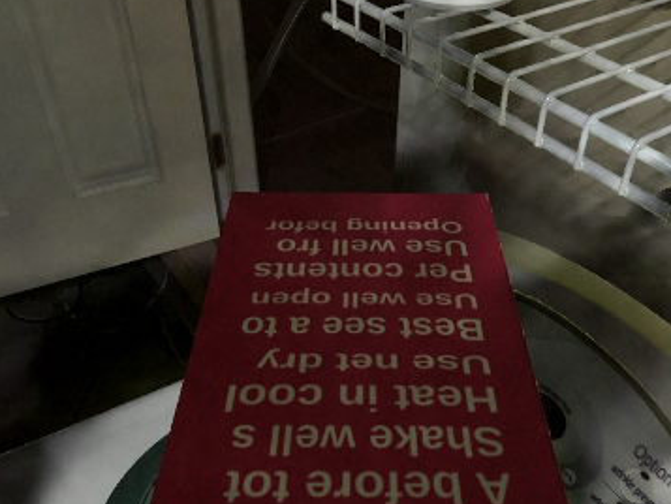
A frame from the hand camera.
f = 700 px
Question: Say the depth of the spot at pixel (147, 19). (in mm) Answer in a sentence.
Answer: The spot at pixel (147, 19) has a depth from the camera of 1528 mm.

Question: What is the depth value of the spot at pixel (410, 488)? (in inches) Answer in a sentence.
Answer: The z-distance from the camera to the spot at pixel (410, 488) is 4.2 in.

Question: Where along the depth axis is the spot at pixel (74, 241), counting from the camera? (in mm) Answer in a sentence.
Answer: From where the picture was taken, the spot at pixel (74, 241) is about 1742 mm away.

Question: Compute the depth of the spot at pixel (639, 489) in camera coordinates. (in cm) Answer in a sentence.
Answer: The camera sees the spot at pixel (639, 489) at a depth of 38.3 cm.

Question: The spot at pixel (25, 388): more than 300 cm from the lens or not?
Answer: no

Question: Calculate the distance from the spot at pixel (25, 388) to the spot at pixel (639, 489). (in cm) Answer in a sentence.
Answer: The Euclidean distance from the spot at pixel (25, 388) to the spot at pixel (639, 489) measures 169.3 cm.

